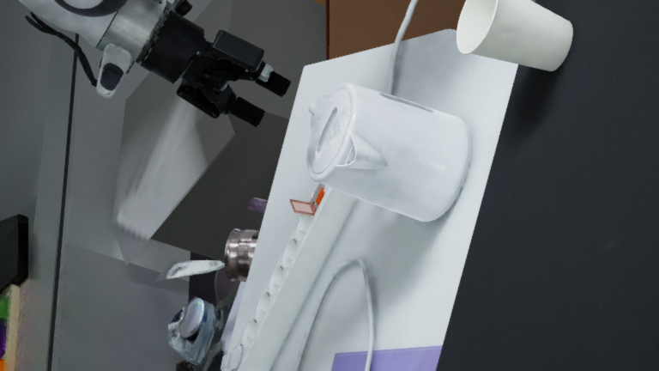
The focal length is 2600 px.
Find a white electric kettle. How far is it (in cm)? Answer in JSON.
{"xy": [363, 127], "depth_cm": 300.9}
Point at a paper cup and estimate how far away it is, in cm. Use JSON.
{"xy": [511, 21], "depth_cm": 285.3}
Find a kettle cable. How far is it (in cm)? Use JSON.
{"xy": [303, 349], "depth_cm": 334.2}
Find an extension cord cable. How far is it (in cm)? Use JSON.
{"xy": [390, 92], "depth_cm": 333.7}
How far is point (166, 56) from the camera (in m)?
3.012
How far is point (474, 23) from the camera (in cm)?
292.5
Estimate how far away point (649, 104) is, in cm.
268.4
